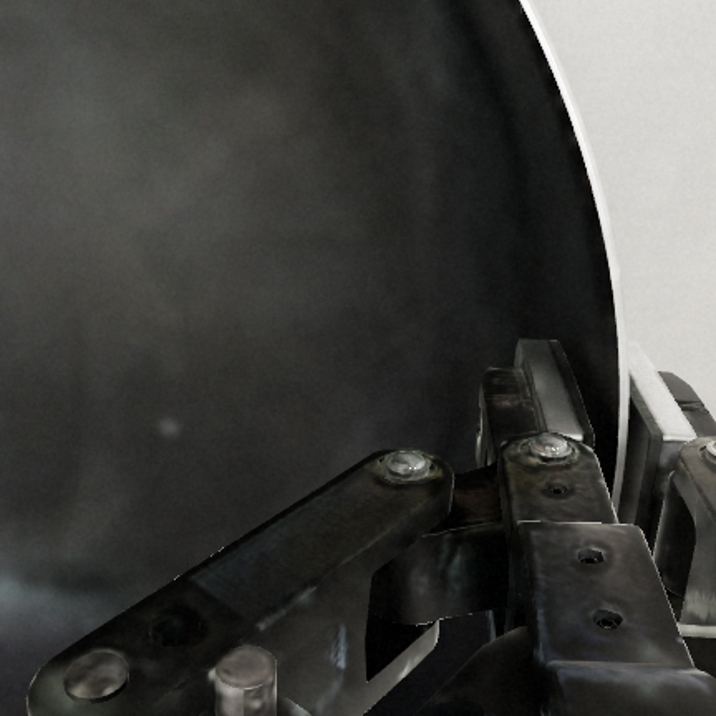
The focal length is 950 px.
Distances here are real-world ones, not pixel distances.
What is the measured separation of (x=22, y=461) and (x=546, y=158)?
16.8cm

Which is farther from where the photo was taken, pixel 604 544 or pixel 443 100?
pixel 443 100

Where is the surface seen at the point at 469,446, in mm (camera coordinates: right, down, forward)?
(27, 21, 228)

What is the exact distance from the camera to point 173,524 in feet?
0.86

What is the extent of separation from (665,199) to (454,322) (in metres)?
0.06

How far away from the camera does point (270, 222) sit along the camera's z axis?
229 millimetres

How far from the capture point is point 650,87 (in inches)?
8.76

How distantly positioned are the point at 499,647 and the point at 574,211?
0.07 m

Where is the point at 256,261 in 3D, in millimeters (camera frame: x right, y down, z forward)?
(-25, -24, 233)

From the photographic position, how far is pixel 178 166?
0.22 m

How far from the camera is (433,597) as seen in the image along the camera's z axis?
117 millimetres

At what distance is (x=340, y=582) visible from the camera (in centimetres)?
10.0

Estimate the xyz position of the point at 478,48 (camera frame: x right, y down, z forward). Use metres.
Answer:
(0.024, -0.061, 0.189)

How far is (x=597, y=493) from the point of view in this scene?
0.11 meters

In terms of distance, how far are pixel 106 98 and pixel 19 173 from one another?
1.14 inches

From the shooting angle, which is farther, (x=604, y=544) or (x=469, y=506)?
(x=469, y=506)

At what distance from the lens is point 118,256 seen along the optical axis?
23.4cm

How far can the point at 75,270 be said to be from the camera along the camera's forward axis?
0.24 metres

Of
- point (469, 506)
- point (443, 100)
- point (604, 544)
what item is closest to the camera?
point (604, 544)

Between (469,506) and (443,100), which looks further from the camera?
(443,100)

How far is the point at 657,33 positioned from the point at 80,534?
197 millimetres

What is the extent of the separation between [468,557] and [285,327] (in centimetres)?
13.1

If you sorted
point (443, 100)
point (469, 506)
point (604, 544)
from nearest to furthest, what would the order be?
1. point (604, 544)
2. point (469, 506)
3. point (443, 100)
